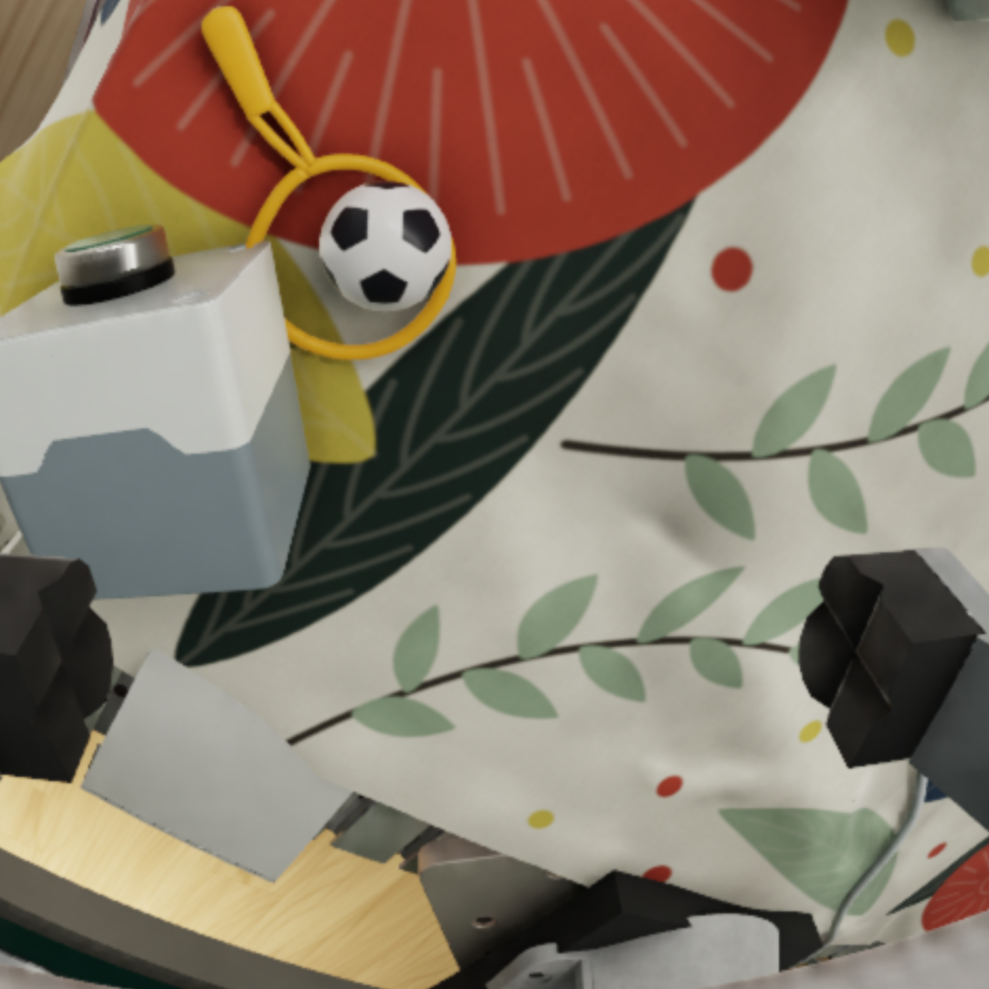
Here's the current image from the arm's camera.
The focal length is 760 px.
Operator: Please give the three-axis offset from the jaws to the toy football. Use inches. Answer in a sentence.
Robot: For the jaws to reach the toy football, they need to travel 0.3 inches to the left, 0.4 inches up and 4.7 inches forward.
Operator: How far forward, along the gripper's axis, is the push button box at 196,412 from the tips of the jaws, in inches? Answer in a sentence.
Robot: In the pointing direction, the distance still to close between the jaws and the push button box at 196,412 is 3.3 inches.
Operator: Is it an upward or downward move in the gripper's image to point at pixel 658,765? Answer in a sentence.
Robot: In my own camera frame, to point at pixel 658,765 I have to go down.
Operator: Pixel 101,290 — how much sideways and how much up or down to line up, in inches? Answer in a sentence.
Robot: To line the gripper up with pixel 101,290, it should move 3.1 inches to the left and 0.3 inches up.
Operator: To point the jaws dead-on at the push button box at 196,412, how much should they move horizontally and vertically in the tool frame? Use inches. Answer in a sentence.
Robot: Aligning the claw with the push button box at 196,412 in the gripper frame takes 2.0 inches to the left and 0.6 inches down.
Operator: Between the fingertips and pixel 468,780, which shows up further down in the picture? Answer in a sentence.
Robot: In the picture, pixel 468,780 appears further down.
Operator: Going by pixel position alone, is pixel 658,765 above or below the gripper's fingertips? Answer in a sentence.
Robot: In the picture, pixel 658,765 is below the gripper's fingertips.
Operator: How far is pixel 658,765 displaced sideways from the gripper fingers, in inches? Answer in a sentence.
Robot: Lining my fingers up with pixel 658,765 takes a sideways move of 4.0 inches to the right.
